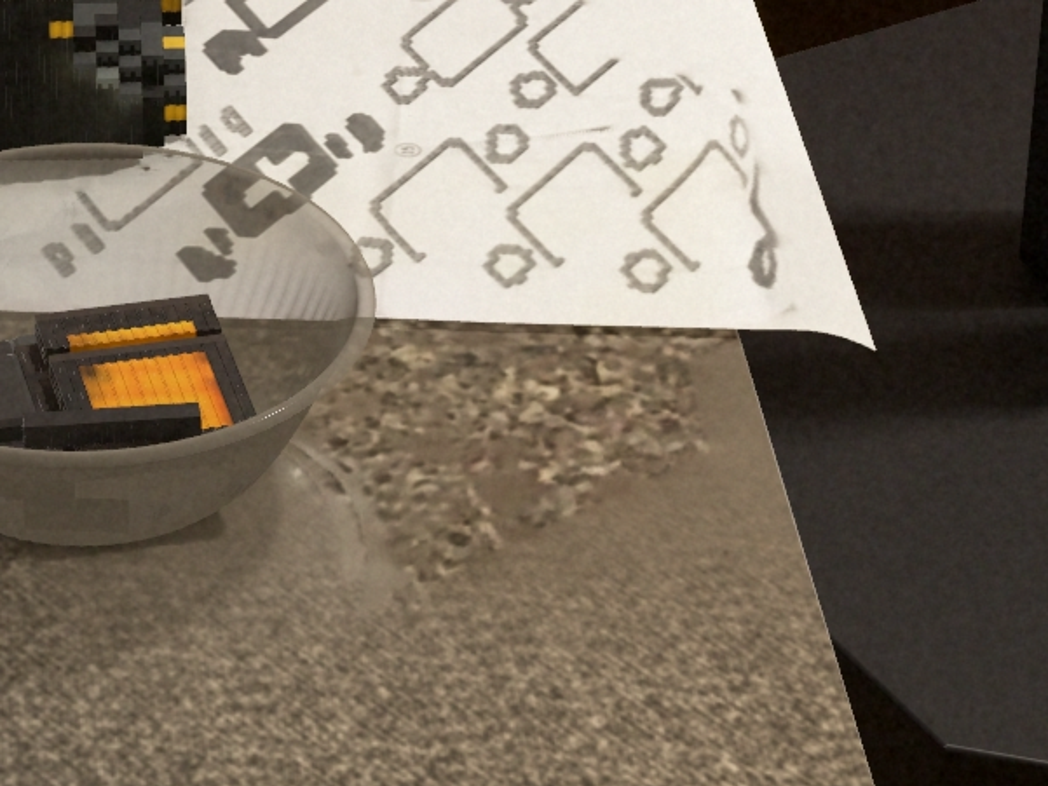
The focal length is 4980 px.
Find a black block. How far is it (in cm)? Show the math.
Location: (102, 429)
Edge pixels: (22, 431), (202, 419)
Apparent span = √((202 - 22)² + (431 - 419)²) = 180 px
Real span ≈ 5.1 cm
Depth = focal length · real span / apparent span = 4980 · 5.1 / 180 = 141.1 cm
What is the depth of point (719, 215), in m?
1.599
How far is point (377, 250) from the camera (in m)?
1.573
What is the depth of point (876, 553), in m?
2.324
